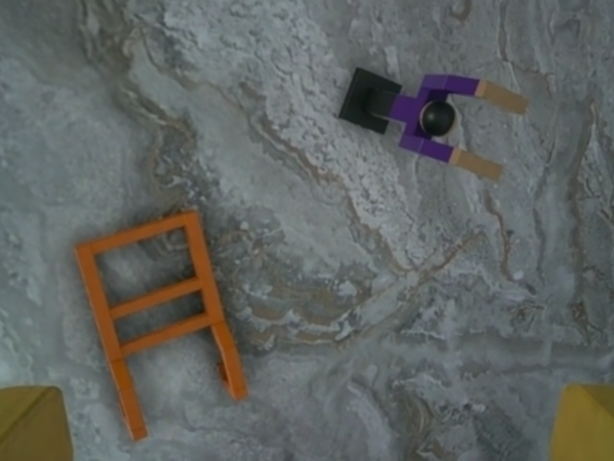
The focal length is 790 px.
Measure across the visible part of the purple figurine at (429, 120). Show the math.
True span ≈ 2.6 cm
Endpoints: (418, 154), (445, 74)
Span in the image = sqrt((445 - 418)^2 + (154 - 74)^2) = 84 px
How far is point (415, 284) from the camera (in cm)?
32.9
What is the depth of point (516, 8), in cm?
31.7
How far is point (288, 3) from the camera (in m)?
0.278
